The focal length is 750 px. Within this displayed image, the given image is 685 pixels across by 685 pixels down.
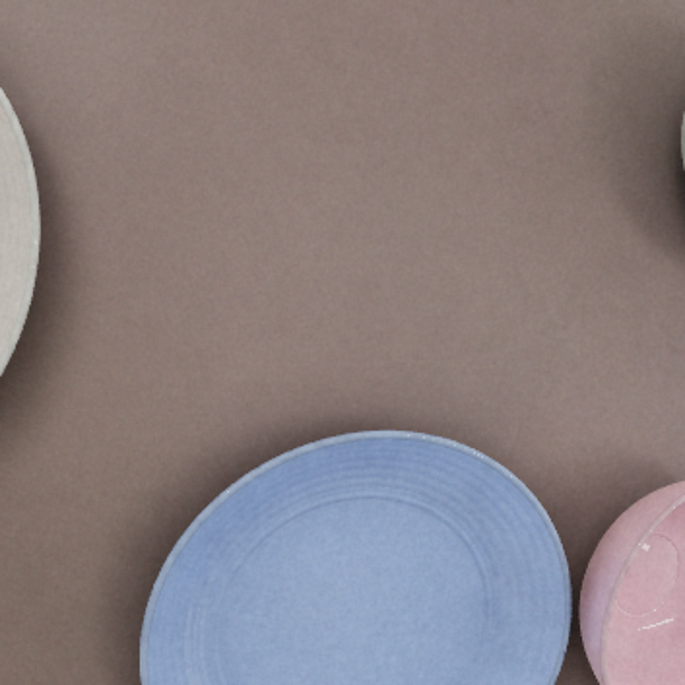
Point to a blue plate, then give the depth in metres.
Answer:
(420,569), 0.334 metres

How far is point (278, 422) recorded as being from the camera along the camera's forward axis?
318 mm

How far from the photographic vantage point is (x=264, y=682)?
0.317 metres

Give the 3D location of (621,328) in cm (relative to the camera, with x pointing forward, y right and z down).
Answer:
(36.2, 14.2, -0.7)

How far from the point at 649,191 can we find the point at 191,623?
1.008ft

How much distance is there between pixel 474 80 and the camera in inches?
13.17

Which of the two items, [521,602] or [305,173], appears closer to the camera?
[305,173]

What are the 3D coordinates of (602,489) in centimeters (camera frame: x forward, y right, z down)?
(36.3, 13.4, 7.5)

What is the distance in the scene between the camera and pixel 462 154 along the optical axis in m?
0.334

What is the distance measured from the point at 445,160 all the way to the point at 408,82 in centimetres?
3.9

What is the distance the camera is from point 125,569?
0.994 ft

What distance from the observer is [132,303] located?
11.79 inches

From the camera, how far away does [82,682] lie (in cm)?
30.0

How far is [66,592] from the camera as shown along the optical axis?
29.7 centimetres

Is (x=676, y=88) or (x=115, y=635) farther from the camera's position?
(x=676, y=88)

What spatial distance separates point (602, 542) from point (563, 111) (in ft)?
0.692

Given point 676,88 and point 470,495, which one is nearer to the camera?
point 470,495

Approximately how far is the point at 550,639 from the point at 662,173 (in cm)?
24.4
